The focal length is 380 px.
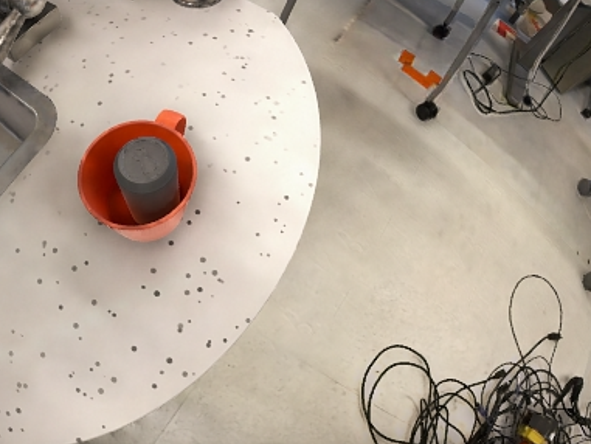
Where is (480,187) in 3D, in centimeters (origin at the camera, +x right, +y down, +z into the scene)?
(54.6, -10.5, 101.8)

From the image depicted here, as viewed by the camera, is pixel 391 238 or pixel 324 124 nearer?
pixel 391 238

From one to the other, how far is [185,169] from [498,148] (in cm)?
119.2

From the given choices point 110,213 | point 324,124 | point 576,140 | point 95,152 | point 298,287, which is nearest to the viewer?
point 95,152

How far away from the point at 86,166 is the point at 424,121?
104.2 cm

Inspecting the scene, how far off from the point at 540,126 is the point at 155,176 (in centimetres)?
153.4

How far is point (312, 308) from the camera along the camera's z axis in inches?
30.55

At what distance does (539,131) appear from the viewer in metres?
1.216

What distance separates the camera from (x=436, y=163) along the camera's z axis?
3.278 feet

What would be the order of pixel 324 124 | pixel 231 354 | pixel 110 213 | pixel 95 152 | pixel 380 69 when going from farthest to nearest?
pixel 380 69
pixel 324 124
pixel 231 354
pixel 110 213
pixel 95 152

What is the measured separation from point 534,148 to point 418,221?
0.675m

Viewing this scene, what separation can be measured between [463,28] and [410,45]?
1.267ft

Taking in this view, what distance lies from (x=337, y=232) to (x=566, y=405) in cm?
93.7

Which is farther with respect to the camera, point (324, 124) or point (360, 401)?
point (324, 124)

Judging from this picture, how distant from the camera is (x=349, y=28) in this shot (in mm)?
1110

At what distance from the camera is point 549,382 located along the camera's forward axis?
2.862 feet

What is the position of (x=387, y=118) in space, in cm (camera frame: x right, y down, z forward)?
(25.8, -28.8, 100.6)

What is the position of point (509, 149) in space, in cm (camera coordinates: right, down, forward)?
(72.7, -24.6, 111.8)

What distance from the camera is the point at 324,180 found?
88.6cm

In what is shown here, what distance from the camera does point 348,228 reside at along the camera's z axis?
859 millimetres

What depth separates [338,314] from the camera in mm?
786

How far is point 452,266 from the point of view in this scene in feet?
2.956

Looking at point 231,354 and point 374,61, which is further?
point 374,61
